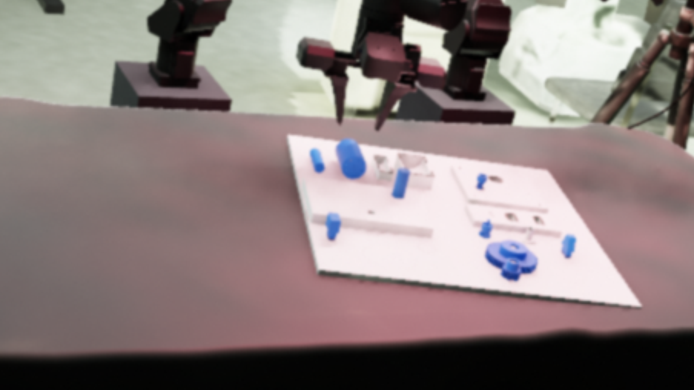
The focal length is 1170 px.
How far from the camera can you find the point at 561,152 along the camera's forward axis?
180.1 centimetres

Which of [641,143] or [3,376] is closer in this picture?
[3,376]

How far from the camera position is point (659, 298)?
1401 millimetres

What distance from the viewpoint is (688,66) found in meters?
2.010

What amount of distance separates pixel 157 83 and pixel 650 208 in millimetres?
732

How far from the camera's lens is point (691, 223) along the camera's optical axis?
1.646 meters

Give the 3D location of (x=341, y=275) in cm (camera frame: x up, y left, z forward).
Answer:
(-8.8, 0.6, 128.6)

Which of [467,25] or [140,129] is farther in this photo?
[467,25]

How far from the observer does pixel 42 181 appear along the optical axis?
4.433 feet

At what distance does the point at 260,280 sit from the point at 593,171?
0.699 m

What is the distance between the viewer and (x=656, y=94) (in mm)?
3155

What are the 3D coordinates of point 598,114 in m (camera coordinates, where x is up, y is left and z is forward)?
(0.145, -0.453, 2.124)

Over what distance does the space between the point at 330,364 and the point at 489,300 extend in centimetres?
23.5

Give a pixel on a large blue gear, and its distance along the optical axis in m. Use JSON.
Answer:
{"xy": [493, 252], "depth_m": 1.386}

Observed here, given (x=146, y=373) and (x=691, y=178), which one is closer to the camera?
(x=146, y=373)

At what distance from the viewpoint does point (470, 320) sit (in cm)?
125.0

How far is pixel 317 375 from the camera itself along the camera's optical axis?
45.61 inches

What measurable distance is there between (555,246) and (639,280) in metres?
0.110

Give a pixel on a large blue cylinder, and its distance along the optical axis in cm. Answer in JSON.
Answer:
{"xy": [350, 163], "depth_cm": 151.5}
